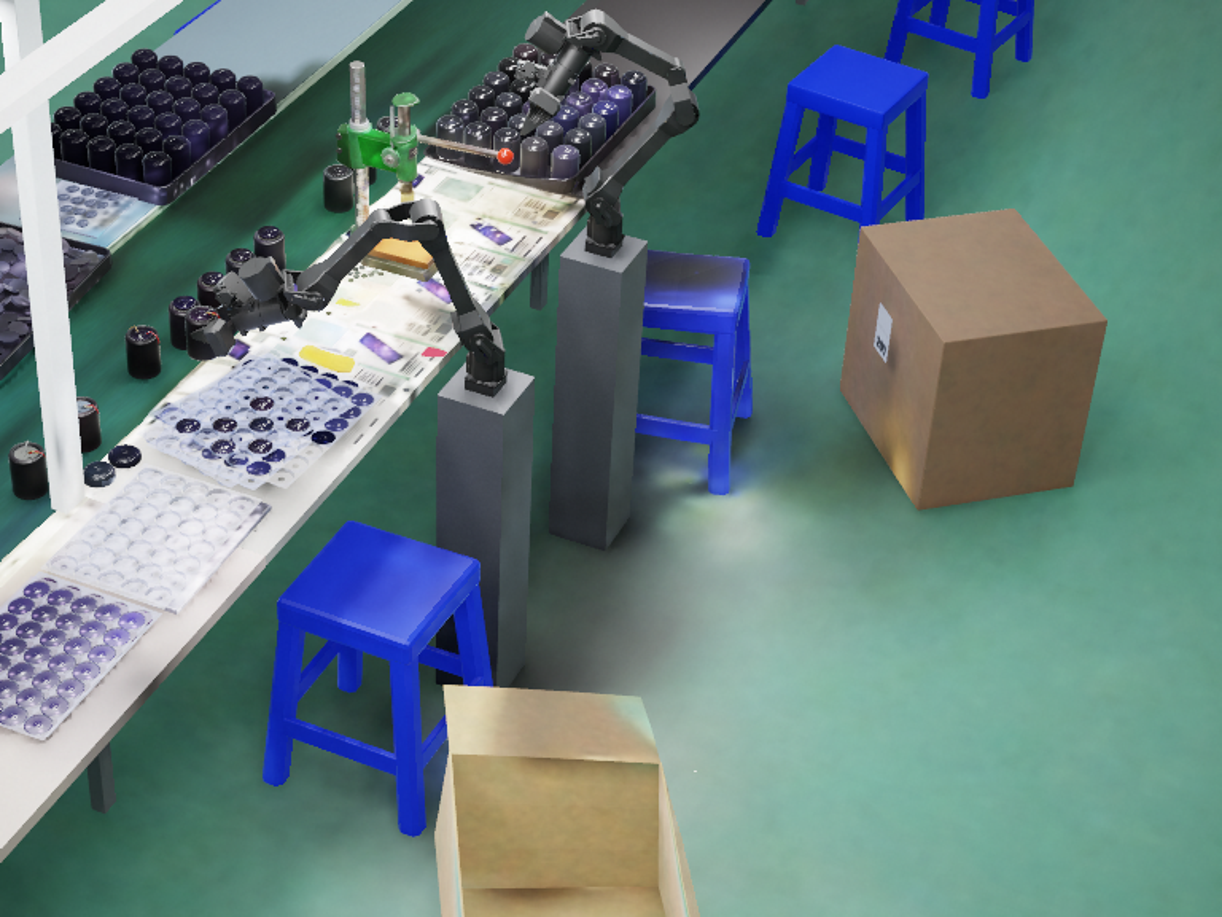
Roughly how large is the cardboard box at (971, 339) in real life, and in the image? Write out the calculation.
Real span: about 68.2 cm
Edges: (956, 215), (991, 499)
Apparent span = sqrt((991 - 956)^2 + (499 - 215)^2) = 286 px
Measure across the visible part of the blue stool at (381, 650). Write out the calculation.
Real span: about 43.4 cm
Edges: (343, 755), (422, 543)
Apparent span = sqrt((422 - 343)^2 + (755 - 543)^2) = 226 px
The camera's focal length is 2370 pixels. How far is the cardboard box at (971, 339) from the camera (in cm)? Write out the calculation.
Depth = focal length * real span / apparent span = 2370 * 68.2 / 286 = 565.2 cm
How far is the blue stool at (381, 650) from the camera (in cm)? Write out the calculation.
Depth = focal length * real span / apparent span = 2370 * 43.4 / 226 = 455.1 cm
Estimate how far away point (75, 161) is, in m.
5.038
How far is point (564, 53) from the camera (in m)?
4.644
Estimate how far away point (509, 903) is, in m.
4.446
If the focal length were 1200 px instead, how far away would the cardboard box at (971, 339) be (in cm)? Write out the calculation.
Depth = focal length * real span / apparent span = 1200 * 68.2 / 286 = 286.2 cm
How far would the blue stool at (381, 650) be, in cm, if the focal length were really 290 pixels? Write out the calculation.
Depth = focal length * real span / apparent span = 290 * 43.4 / 226 = 55.7 cm
